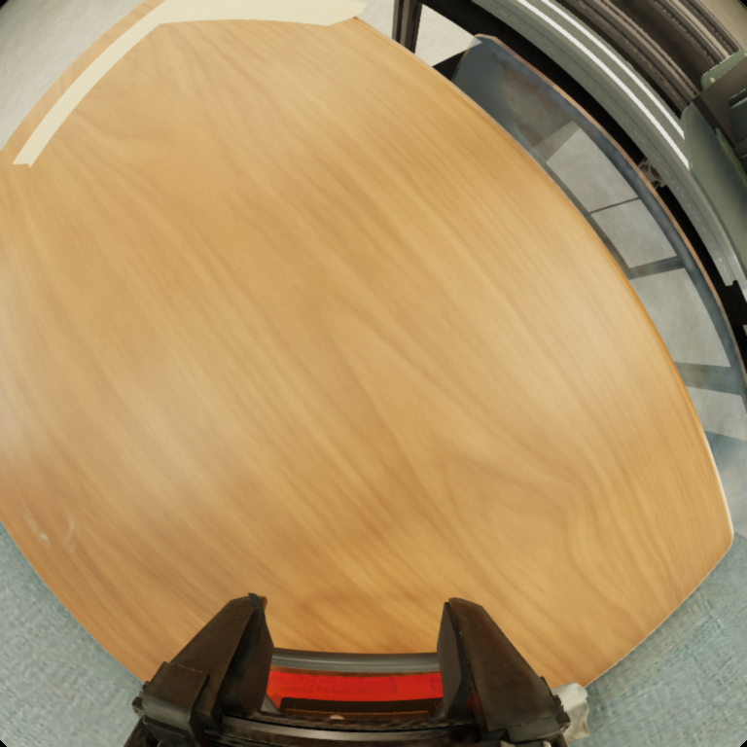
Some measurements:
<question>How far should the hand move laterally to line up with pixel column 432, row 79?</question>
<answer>right 3 centimetres</answer>
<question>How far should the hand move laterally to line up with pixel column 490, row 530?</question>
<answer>right 6 centimetres</answer>
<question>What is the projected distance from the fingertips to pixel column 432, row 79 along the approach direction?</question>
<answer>about 6 centimetres</answer>
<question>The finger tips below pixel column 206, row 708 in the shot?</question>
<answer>no</answer>
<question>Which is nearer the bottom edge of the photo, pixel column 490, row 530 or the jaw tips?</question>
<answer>the jaw tips</answer>
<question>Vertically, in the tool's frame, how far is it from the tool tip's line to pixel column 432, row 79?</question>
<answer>up 21 centimetres</answer>
